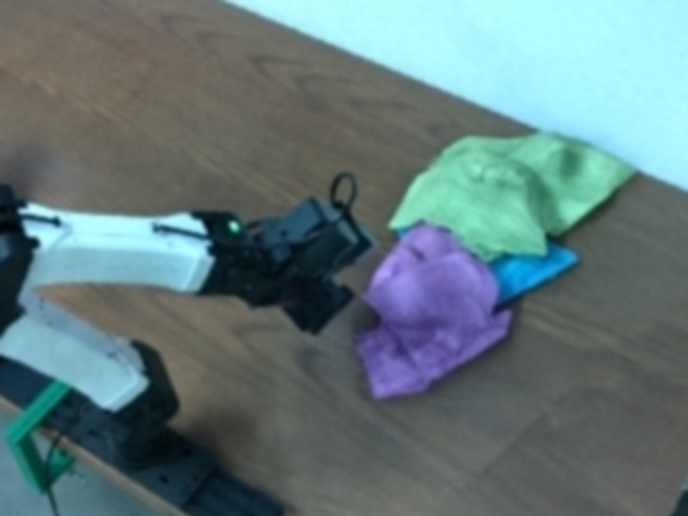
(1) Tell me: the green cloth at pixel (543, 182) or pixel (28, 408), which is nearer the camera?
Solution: pixel (28, 408)
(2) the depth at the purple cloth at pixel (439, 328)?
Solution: around 4 ft
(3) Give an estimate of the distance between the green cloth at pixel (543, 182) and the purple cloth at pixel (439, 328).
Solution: around 1 ft
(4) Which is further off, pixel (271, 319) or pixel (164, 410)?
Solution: pixel (271, 319)
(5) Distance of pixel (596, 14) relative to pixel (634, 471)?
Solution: around 2 ft
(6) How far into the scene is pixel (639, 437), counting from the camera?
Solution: around 4 ft
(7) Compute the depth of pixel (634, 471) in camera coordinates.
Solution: around 4 ft
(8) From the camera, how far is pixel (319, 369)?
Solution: around 4 ft
